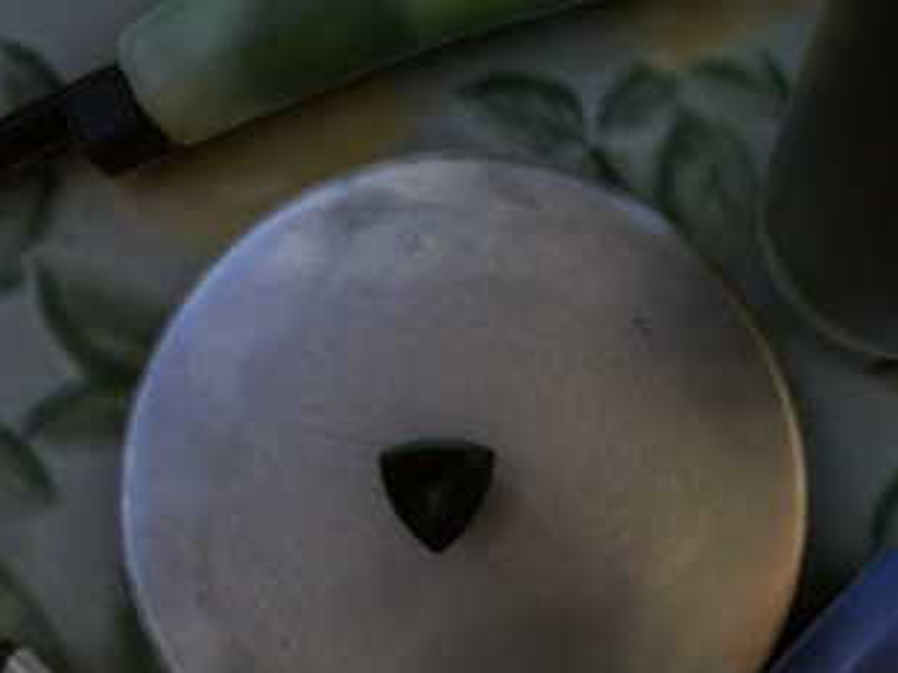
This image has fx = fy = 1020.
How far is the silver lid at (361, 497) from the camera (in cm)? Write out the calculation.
Actual size ≈ 15.4 cm
Edge pixels: (117, 497), (807, 497)
Size in the image = 807 − 117 = 690 px
Depth = focal length × actual size ÷ size in the image = 1020 × 15.4 ÷ 690 = 22.8 cm
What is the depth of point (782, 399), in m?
0.225
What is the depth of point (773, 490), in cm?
22.3
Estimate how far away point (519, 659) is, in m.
0.221
